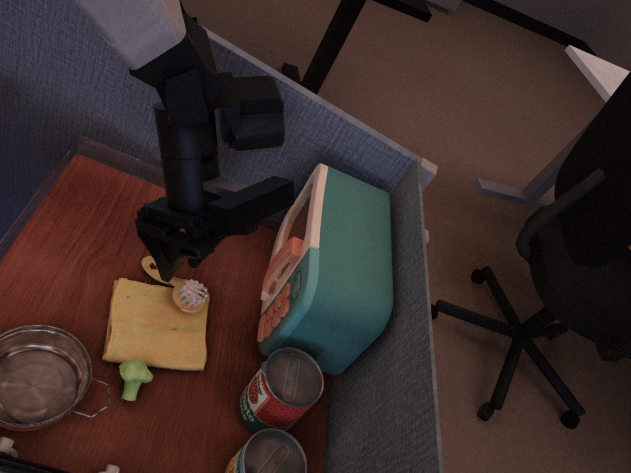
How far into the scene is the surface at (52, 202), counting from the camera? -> Approximately 64.7 cm.
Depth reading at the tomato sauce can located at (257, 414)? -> I'd estimate 54.7 cm.
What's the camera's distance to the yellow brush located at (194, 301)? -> Looks like 60.3 cm.
